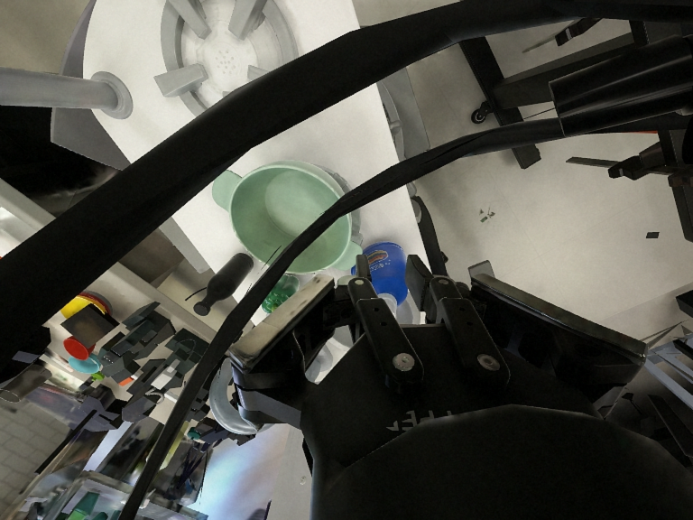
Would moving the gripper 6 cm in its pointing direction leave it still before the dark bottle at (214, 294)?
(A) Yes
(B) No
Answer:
A
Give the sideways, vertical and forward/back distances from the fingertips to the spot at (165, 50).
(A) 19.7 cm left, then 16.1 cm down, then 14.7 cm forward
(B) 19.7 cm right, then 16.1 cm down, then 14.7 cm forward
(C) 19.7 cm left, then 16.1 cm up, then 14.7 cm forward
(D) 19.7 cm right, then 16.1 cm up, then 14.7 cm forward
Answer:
C
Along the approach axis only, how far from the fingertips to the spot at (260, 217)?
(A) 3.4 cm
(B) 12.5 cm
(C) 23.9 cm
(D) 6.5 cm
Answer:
B
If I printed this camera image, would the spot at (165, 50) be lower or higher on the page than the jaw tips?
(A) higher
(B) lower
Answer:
A
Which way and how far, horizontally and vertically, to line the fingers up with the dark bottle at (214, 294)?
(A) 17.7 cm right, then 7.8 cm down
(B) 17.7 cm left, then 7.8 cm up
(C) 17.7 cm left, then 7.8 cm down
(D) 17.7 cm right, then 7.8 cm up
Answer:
C
